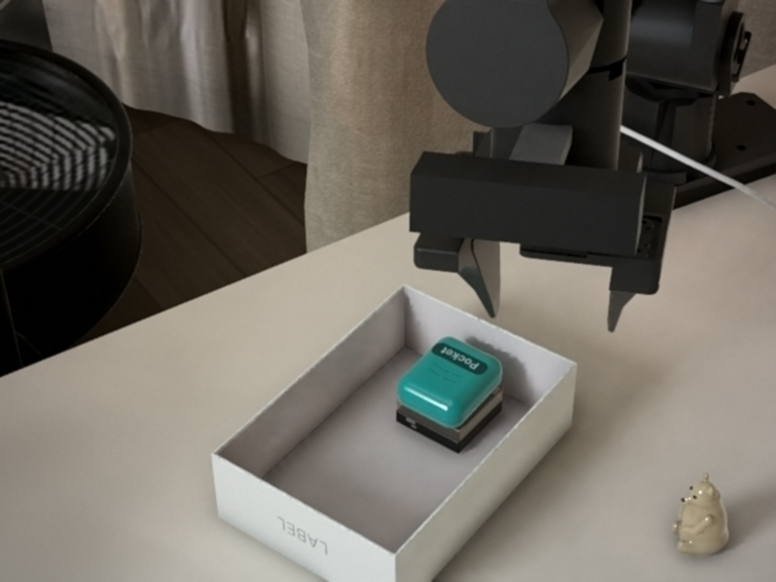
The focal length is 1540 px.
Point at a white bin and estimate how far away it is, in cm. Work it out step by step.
Location: (323, 432)
Endpoints: (313, 363), (485, 519)
Size in pixels = √((485 − 313)² + (519 − 363)²) = 232 px
True size ≈ 12.5 cm
Distance from the camera = focal length × true size / size in pixels = 1540 × 12.5 / 232 = 83.0 cm
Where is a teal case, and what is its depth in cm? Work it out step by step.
Location: (445, 393)
Endpoints: (419, 413), (479, 349)
Size in pixels = √((479 − 419)² + (413 − 349)²) = 88 px
True size ≈ 4.9 cm
Distance from the camera = focal length × true size / size in pixels = 1540 × 4.9 / 88 = 85.8 cm
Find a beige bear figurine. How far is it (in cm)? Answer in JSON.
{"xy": [694, 523], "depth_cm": 76.4}
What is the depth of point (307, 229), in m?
1.26
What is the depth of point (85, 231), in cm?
155.0
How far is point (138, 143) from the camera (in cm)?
237.4
